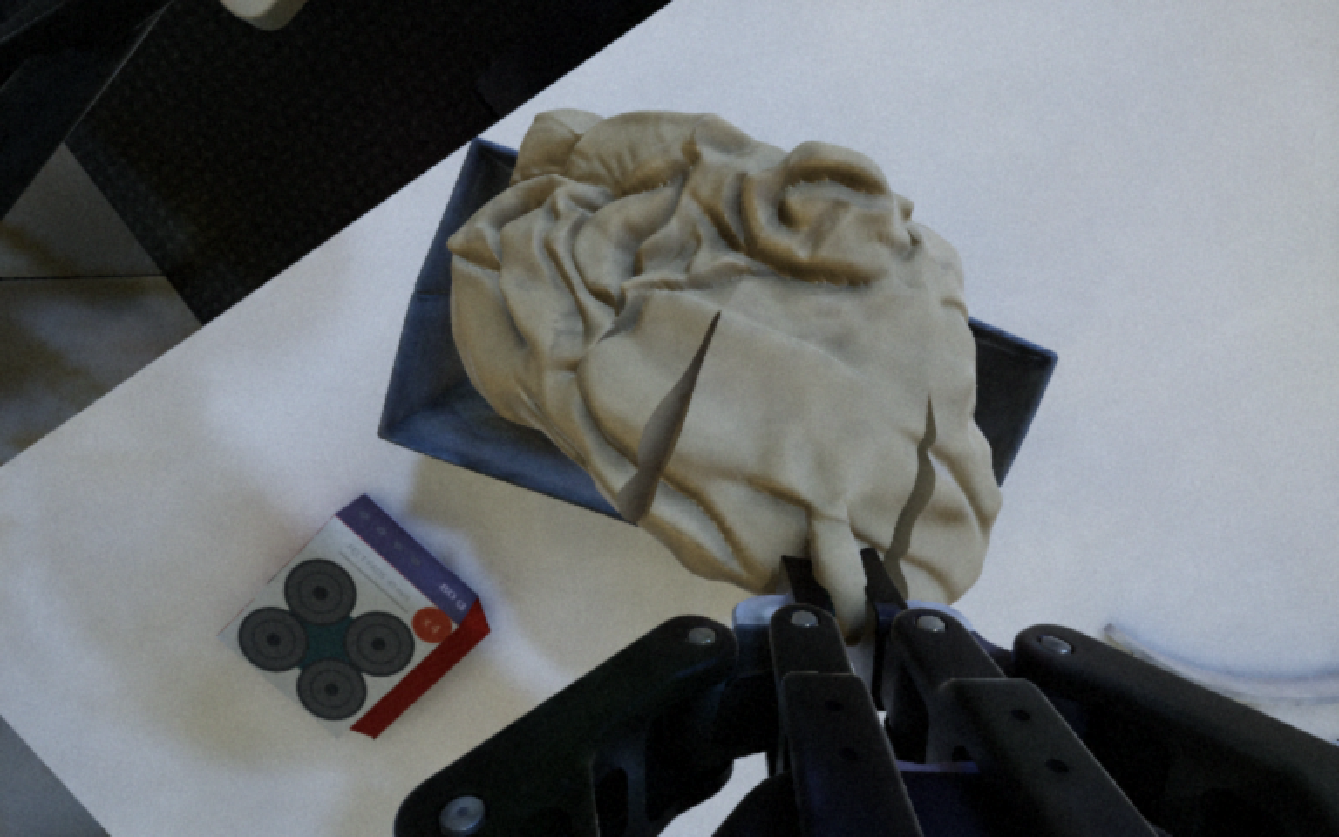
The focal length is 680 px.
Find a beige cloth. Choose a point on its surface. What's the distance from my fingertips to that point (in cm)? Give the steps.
Where the fingertips would meet: at (818, 574), depth ≈ 16.5 cm
Beige cloth: at (724, 431), depth ≈ 15.5 cm
Forward = object depth − fingertip depth = 15.5 − 16.5 = -1.0 cm
Right of the fingertips ≈ -2.4 cm
Down from the fingertips ≈ -3.5 cm
Straight-line distance = √(forward² + right² + down²) = √((-1.0)² + (-2.4)² + (-3.5)²) = 4.4 cm
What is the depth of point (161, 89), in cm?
117.0
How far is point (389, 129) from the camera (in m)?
1.173
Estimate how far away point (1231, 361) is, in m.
0.434
